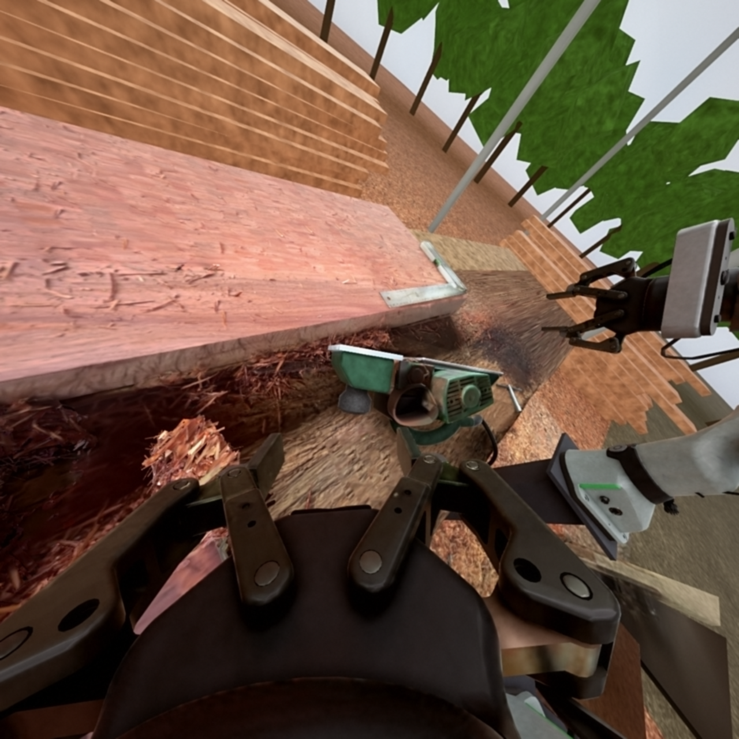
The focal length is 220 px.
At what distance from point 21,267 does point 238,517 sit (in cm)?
37.6

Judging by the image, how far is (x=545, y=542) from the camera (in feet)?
0.21

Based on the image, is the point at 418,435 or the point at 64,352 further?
the point at 418,435

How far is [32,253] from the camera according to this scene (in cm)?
23.5

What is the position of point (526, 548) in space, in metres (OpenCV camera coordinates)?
(0.045, 0.051, 0.063)

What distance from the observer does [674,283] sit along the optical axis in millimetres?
249

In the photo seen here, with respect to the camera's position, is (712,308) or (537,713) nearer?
(712,308)

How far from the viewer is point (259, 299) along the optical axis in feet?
1.11

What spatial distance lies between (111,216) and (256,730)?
488 millimetres

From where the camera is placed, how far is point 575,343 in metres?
0.37

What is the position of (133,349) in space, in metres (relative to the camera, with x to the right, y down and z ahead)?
(-0.249, -0.021, 0.235)

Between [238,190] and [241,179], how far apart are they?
4.6 cm

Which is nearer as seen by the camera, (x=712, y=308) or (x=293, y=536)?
(x=293, y=536)

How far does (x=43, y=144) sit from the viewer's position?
0.976 ft

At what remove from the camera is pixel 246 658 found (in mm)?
46

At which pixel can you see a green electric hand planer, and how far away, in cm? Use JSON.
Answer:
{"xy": [411, 380], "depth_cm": 34.3}

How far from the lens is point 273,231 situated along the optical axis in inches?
16.91

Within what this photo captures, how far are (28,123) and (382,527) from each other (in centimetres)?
64.5
